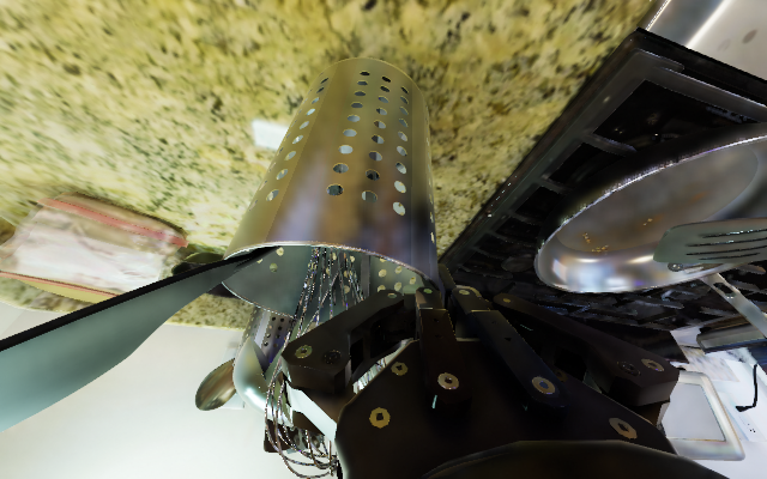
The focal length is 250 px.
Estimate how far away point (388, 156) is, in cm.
13.5
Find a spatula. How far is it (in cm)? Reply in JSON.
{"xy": [71, 347], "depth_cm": 8.6}
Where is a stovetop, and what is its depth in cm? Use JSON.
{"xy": [646, 64], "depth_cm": 19.9}
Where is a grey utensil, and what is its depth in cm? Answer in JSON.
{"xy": [684, 235], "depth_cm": 29.8}
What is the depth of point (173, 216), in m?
0.400
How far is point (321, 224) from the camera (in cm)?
10.0
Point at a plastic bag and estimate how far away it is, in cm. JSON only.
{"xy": [90, 235], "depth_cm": 36.2}
